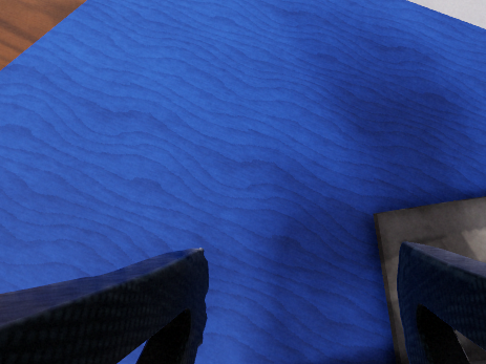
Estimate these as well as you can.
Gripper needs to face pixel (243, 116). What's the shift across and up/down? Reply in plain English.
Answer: Needs 0.028 metres left and 0.023 metres up to point at pixel (243, 116).
